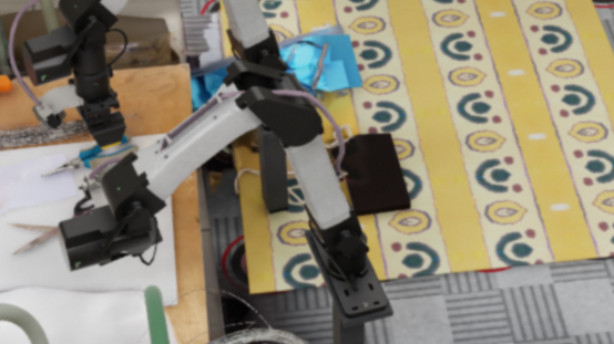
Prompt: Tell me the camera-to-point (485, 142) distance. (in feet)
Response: 9.4 ft from the camera.

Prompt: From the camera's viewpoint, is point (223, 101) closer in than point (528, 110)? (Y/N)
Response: Y

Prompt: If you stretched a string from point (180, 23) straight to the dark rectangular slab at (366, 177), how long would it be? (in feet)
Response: 2.3 ft

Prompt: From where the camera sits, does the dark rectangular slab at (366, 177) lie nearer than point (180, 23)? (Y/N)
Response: Y

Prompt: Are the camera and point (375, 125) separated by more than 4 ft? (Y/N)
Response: Y

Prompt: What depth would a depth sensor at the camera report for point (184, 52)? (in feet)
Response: 10.4 ft from the camera.

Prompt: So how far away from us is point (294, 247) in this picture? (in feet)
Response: It's about 8.8 ft away.

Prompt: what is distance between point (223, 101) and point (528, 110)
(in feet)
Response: Looks like 3.9 ft.

